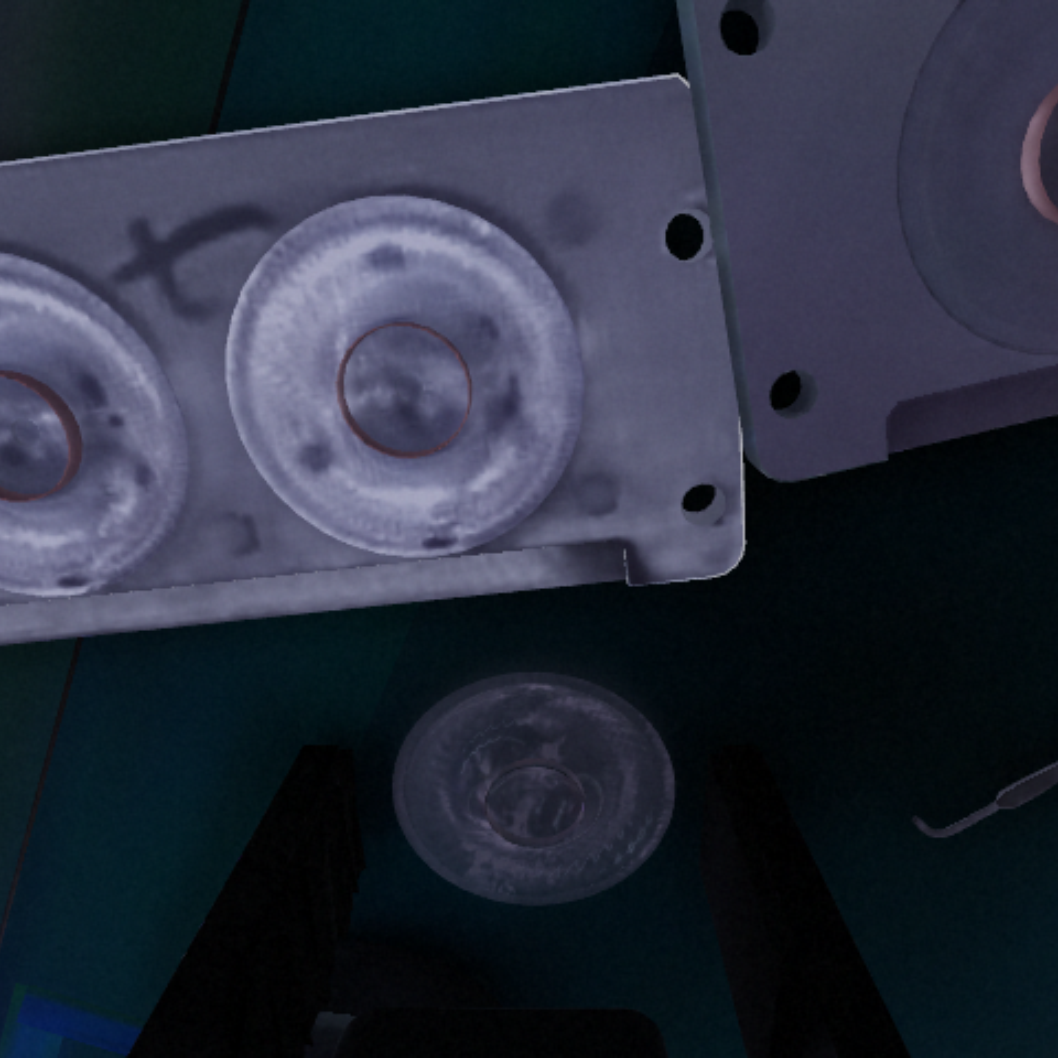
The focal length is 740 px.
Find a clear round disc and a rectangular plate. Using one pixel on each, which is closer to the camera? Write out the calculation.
Clear round disc: at (497, 816), depth: about 14.6 cm
Rectangular plate: at (397, 430), depth: about 11.7 cm
Comparison: 11.7 < 14.6
Closer to the camera: rectangular plate
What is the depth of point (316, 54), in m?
0.10
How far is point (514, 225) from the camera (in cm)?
10.5
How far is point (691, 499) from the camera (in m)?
0.13
